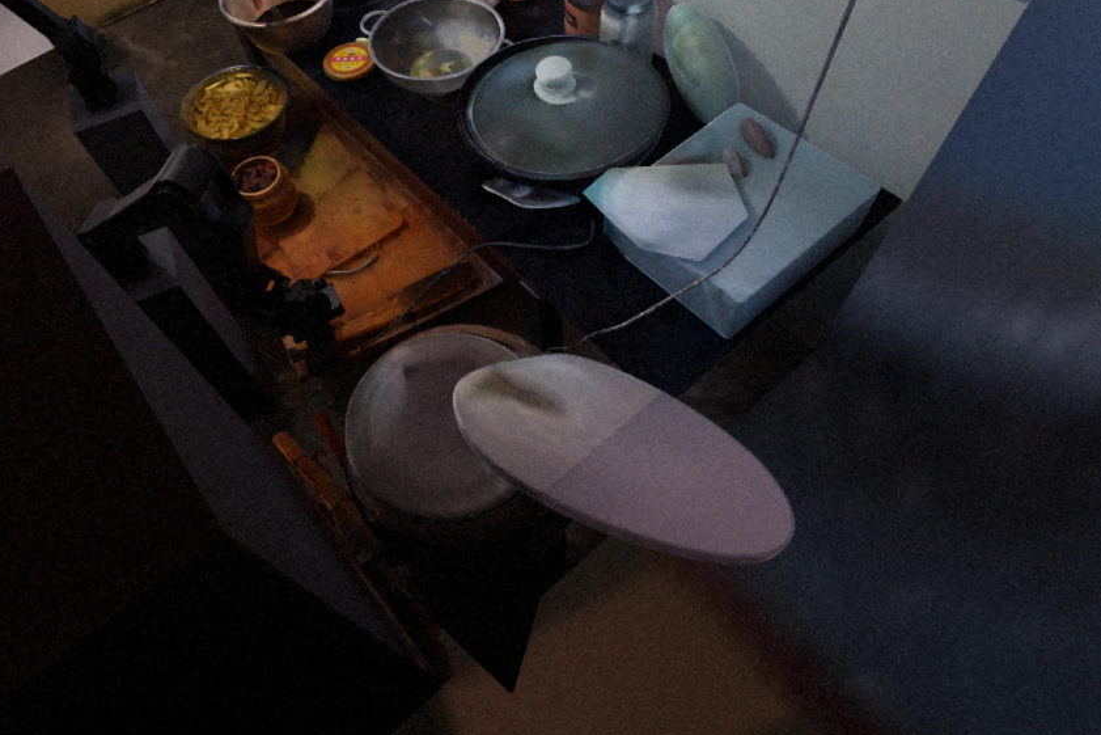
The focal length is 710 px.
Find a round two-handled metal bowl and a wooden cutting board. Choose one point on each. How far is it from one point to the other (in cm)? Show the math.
Round two-handled metal bowl: at (416, 18), depth ~ 137.4 cm
Wooden cutting board: at (325, 184), depth ~ 154.1 cm
Offset across the image ~ 36.0 cm
Depth offset = 154.1 - 137.4 = 16.7 cm
Total distance = sqrt(offset across the image**2 + depth offset**2) = sqrt(36.0**2 + 16.7**2) = 39.7 cm
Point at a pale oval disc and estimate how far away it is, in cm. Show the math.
Location: (665, 460)
Edge pixels: (462, 377), (789, 541)
Apparent span = sqrt((789 - 462)**2 + (541 - 377)**2) = 366 px
Physical span ~ 41.6 cm
Depth = focal length * physical span / apparent span = 710 * 41.6 / 366 = 80.7 cm
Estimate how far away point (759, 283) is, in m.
0.92
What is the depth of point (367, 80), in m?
1.38
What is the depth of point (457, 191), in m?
1.19
